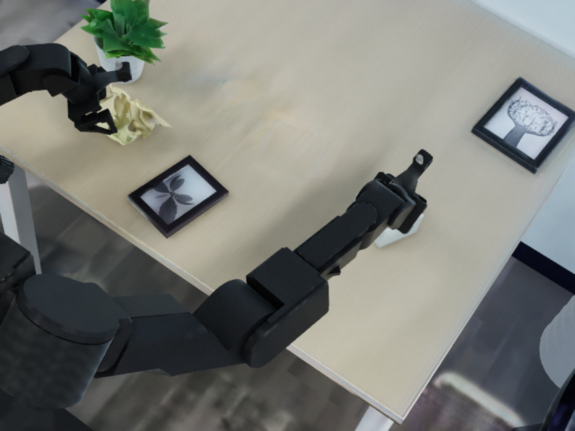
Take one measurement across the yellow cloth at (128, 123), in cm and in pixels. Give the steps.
Physical span ~ 9.0 cm
Endpoints: (117, 141), (142, 102)
Span in the image = sqrt((142 - 117)**2 + (141 - 102)**2) = 46 px
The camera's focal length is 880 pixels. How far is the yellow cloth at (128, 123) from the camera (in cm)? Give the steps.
Depth = focal length * physical span / span in the image = 880 * 9.0 / 46 = 172.2 cm
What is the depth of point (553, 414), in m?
1.509
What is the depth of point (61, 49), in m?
1.540
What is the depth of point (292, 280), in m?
1.311
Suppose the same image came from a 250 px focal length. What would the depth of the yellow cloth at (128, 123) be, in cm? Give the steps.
Depth = focal length * physical span / span in the image = 250 * 9.0 / 46 = 48.9 cm
